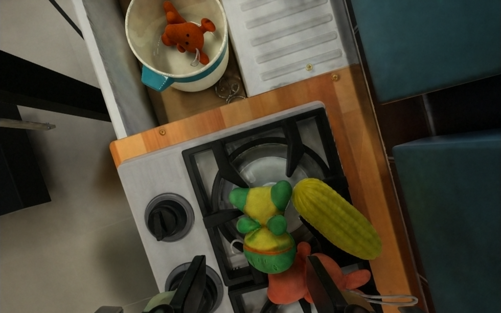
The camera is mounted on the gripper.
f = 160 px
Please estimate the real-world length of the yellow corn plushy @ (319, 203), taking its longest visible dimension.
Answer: My estimate is 86 millimeters.
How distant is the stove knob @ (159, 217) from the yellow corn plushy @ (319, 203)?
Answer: I'd say 134 millimeters.
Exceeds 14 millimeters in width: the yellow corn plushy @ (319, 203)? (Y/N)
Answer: Y
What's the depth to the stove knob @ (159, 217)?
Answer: It's 146 millimeters away.
